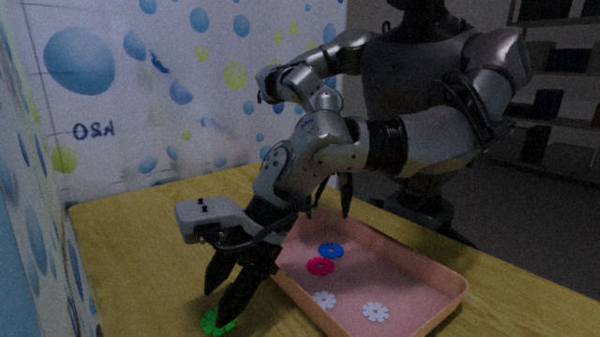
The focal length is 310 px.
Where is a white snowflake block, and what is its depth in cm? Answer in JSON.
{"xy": [378, 315], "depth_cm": 36.9}
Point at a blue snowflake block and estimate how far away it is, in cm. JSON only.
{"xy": [322, 248], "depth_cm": 49.8}
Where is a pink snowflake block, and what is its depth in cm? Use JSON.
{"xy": [315, 270], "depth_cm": 44.7}
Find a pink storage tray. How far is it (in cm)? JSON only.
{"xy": [404, 281], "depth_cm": 42.9}
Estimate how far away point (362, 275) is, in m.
0.440
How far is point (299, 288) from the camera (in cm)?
36.0
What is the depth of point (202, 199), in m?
0.314
